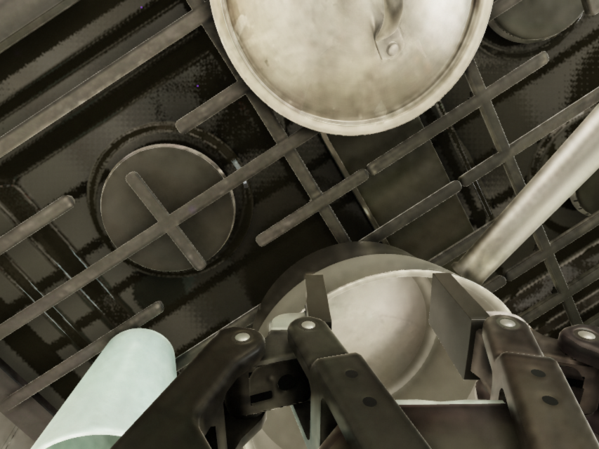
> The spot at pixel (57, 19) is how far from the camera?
294 mm.
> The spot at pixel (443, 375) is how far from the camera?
367 mm.
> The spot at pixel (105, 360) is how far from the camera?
286 mm.
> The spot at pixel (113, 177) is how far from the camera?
330 mm.
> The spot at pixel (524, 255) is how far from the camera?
454 mm.
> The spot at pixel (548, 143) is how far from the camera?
418 mm.
